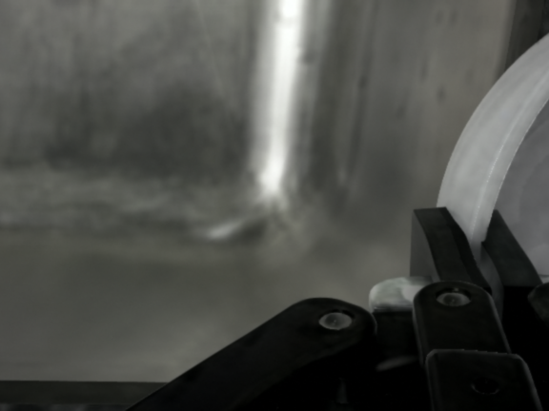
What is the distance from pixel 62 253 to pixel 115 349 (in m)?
0.076

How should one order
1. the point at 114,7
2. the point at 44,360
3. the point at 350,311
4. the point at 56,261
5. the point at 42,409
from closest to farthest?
the point at 350,311 → the point at 42,409 → the point at 44,360 → the point at 56,261 → the point at 114,7

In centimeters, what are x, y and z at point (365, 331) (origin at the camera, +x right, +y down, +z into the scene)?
(1.3, 1.8, 11.8)

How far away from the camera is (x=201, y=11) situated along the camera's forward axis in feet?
1.075

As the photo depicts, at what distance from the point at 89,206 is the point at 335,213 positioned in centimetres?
9.6

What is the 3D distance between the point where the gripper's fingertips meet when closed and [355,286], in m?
0.103

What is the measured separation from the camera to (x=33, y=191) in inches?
12.71

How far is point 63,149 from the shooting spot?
0.325m

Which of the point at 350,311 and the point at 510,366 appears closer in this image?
the point at 510,366

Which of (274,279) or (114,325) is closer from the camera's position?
(114,325)

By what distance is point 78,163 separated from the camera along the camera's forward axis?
328 millimetres

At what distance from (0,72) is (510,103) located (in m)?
0.218

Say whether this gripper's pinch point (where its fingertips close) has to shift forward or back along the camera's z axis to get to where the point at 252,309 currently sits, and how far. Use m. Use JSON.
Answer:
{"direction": "forward", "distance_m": 0.110}

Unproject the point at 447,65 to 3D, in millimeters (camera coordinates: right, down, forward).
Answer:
(52, -42, 254)

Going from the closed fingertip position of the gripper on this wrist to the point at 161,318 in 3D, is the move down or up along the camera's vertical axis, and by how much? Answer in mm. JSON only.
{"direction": "down", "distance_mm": 26}

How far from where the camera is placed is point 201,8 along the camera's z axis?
0.327 metres

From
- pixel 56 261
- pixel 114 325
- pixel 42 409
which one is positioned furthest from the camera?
pixel 56 261

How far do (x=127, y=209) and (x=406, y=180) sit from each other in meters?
0.116

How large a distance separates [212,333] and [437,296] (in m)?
0.144

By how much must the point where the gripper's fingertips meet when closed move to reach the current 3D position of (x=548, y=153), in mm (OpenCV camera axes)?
(31, -22, 34)

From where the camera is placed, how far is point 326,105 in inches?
13.04

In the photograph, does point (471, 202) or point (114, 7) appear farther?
point (114, 7)

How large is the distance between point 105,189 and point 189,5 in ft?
0.260

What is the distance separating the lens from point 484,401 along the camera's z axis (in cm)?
9.5

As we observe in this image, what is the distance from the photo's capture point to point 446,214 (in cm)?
16.3

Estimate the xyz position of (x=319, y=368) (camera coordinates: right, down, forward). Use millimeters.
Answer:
(6, 22, 114)

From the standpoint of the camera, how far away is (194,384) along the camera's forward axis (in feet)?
0.350
